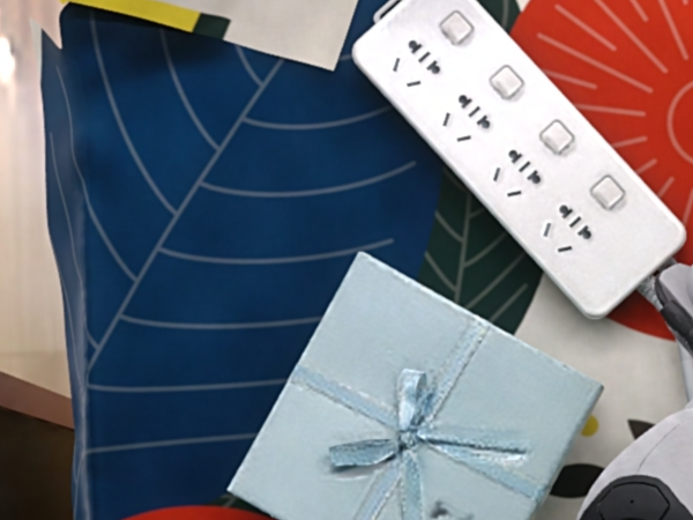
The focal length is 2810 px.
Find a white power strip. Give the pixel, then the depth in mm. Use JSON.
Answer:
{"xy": [489, 128], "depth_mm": 1567}

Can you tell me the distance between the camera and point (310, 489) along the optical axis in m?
1.513

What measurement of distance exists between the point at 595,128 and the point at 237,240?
0.699 ft

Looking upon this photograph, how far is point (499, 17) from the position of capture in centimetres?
160.1

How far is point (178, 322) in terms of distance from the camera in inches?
62.84

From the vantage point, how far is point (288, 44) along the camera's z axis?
1.604 metres

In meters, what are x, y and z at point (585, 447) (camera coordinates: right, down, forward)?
(0.134, 0.105, 1.577)

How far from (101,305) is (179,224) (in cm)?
6.4

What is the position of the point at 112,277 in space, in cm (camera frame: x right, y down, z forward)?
(-13.3, 1.0, 160.4)

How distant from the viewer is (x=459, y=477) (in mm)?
1508

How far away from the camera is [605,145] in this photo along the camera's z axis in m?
1.562

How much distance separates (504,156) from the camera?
1.565 m

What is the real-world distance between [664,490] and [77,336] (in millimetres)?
501

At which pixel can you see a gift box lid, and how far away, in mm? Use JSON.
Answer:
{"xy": [438, 431], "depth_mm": 1507}

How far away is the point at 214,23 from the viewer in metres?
1.603

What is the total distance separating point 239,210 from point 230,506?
16.8cm
